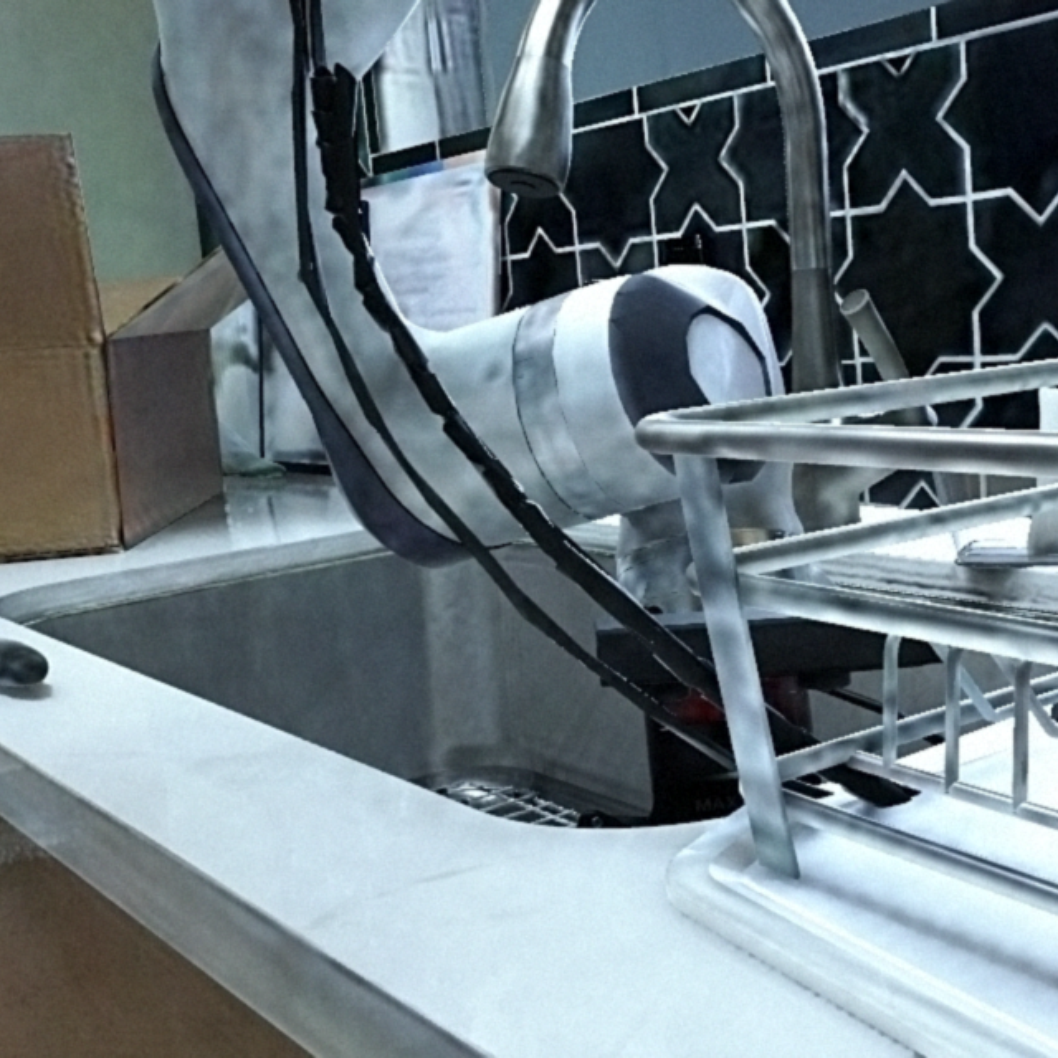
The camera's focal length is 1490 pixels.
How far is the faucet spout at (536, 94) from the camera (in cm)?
80.9
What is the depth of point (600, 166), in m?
1.26
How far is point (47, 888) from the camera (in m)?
0.68
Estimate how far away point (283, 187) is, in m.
0.56
